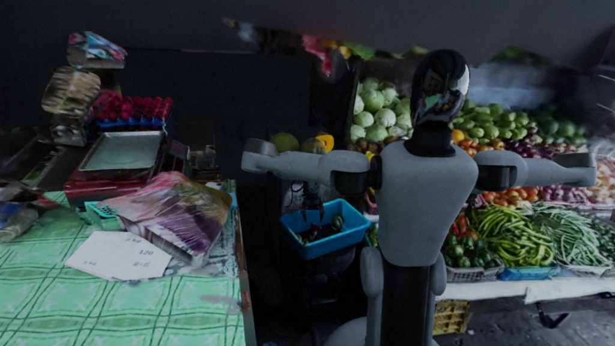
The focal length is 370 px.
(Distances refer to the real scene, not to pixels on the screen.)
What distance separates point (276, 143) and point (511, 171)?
116.3cm

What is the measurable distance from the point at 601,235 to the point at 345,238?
1369mm

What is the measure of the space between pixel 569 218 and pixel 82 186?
83.66 inches

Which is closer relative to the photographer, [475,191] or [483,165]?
[483,165]

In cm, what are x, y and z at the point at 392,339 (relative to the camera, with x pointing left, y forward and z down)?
(-28.3, 121.9, 55.2)

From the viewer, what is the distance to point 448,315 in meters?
1.773

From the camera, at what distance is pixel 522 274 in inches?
65.91

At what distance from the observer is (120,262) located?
1.120 metres

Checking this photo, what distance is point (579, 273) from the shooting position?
5.659 ft

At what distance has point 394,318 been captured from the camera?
120.7 centimetres

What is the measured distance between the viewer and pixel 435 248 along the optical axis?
1120 mm

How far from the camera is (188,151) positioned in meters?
1.516

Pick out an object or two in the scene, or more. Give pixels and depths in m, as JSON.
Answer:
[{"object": "scale pan", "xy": [112, 155], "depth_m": 1.326}]

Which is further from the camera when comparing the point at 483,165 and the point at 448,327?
the point at 448,327

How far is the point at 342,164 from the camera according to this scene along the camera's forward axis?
3.401ft

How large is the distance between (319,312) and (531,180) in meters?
1.100

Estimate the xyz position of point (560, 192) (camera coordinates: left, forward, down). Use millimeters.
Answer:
(-1356, 1967, 105)

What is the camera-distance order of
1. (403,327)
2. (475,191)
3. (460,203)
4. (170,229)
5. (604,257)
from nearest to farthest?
(460,203) → (170,229) → (403,327) → (475,191) → (604,257)
